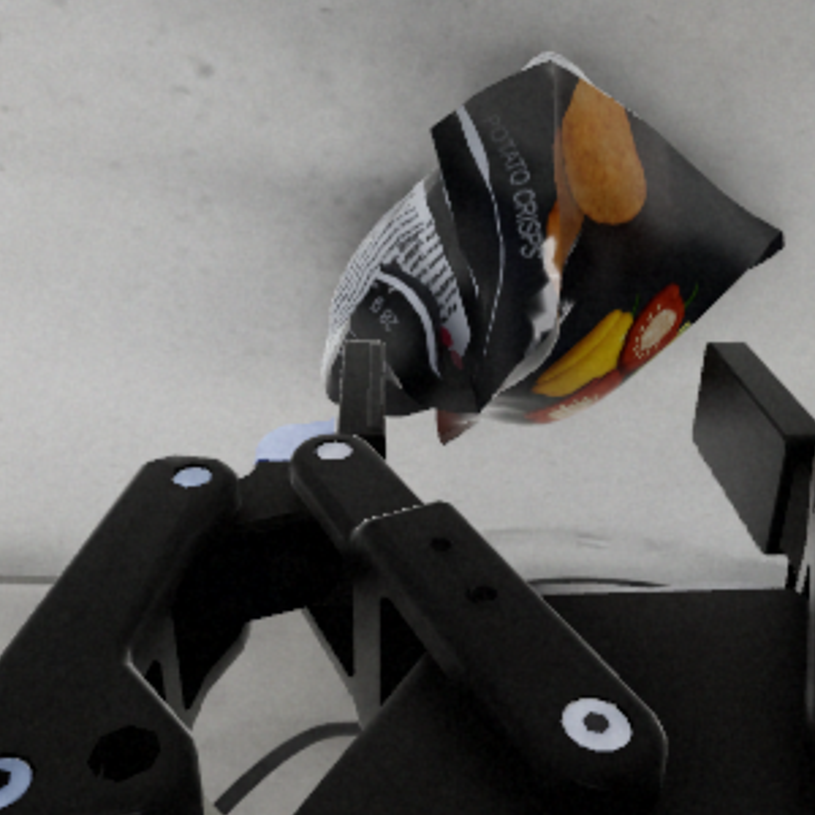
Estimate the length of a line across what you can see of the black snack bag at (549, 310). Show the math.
Actual span ≈ 8.0 cm
Edge pixels: (407, 196), (632, 377)
Span in pixels = √((632 − 407)² + (377 − 196)²) = 289 px
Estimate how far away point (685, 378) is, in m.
0.341
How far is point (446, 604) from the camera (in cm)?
8.9
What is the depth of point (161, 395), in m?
0.320
